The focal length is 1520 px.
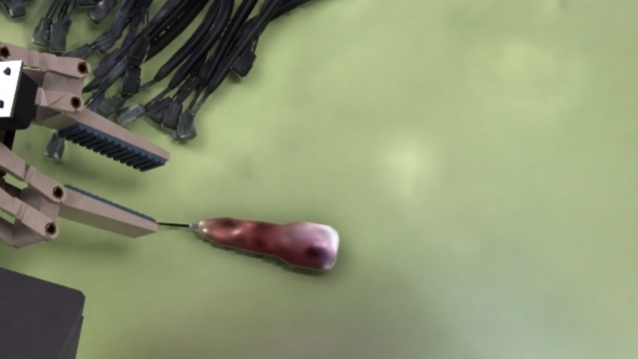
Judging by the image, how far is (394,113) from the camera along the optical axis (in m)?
0.856

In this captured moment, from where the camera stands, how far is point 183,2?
0.842 meters

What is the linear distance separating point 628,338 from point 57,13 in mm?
363

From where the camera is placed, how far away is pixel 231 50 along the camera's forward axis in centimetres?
85.2

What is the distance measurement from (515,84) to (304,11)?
12.8 cm

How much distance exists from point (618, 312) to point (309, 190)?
0.181 m

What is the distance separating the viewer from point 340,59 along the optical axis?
0.863m

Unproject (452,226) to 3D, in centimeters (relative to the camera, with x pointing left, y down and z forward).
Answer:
(-7.3, 2.6, 83.6)

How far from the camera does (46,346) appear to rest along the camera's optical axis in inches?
14.03

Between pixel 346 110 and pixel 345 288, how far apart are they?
104 mm

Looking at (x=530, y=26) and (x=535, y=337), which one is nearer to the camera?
(x=535, y=337)

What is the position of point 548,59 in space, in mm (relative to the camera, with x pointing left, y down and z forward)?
(-132, -69, 876)

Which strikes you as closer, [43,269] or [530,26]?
[43,269]

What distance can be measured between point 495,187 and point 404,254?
66 millimetres

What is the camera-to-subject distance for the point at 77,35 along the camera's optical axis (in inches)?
33.55

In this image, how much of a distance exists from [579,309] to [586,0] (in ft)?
0.615

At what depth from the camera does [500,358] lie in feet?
2.669

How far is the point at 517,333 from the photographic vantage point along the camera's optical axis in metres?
0.819

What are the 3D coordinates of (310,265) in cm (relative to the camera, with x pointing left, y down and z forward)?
(0.5, 4.6, 80.3)

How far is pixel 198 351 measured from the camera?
31.43 inches

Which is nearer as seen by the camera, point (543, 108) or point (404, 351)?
point (404, 351)
